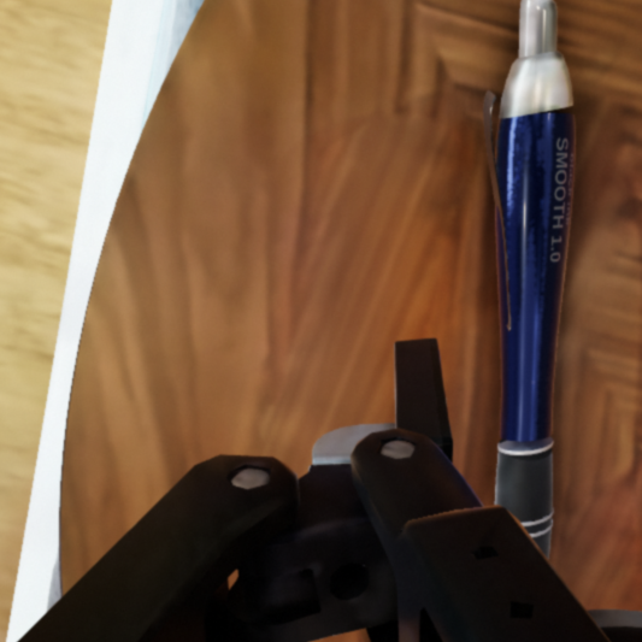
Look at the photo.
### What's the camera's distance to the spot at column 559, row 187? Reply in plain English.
It's about 179 millimeters away.

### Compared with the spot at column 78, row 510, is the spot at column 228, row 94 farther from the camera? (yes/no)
no

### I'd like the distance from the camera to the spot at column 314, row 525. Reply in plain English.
About 119 millimeters.

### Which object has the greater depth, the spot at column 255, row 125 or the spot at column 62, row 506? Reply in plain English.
Looks like the spot at column 62, row 506.

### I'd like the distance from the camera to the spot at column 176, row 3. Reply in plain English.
Maybe 697 millimeters.

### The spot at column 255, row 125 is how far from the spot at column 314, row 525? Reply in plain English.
My estimate is 95 millimeters.

